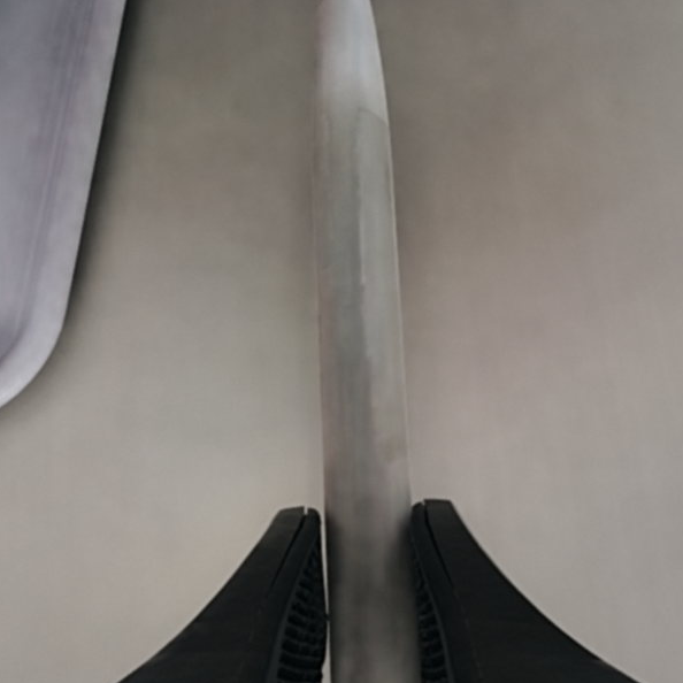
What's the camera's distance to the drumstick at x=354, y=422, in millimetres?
120

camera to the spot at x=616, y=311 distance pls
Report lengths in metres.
0.202

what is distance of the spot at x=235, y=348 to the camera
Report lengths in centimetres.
19.6

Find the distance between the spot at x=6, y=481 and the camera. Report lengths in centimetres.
18.7

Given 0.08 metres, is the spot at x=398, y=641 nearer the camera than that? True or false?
false

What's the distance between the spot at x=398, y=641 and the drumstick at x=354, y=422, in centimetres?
3.3

